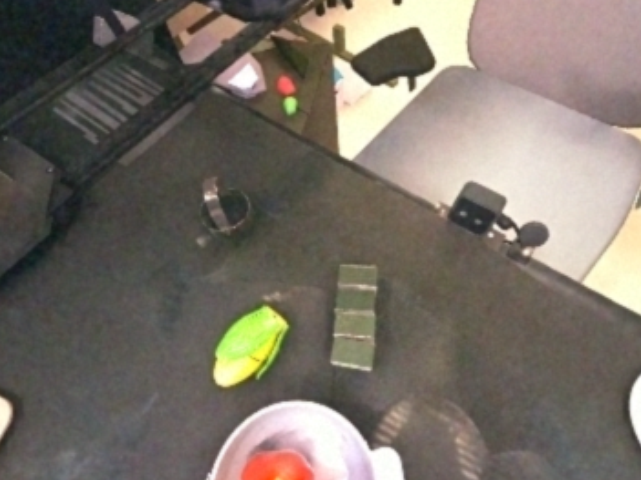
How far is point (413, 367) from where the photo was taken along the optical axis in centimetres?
29.5

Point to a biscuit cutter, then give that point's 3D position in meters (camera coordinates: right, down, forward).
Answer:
[214,199], at (-0.099, -0.037, 0.322)

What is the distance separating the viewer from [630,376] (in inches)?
10.59

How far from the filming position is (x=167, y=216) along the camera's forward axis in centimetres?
40.2

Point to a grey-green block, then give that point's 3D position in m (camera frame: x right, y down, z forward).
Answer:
[342,327], at (0.022, 0.079, 0.283)

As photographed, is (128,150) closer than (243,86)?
Yes

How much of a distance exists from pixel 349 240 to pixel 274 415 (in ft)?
0.618

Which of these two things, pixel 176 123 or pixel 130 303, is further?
pixel 176 123

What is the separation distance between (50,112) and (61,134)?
5.3 centimetres

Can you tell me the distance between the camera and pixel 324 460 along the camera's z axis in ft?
0.878

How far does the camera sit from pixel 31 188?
394 mm

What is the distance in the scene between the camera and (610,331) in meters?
0.288

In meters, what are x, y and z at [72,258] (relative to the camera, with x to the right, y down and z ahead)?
(-0.275, 0.022, 0.389)

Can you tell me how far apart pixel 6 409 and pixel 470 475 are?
411 mm

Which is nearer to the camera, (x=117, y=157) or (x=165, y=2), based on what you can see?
(x=117, y=157)

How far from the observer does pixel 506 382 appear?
0.280m

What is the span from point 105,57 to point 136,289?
1.319 feet

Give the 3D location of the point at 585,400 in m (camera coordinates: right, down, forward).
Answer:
(0.241, 0.146, 0.266)

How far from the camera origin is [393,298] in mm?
327
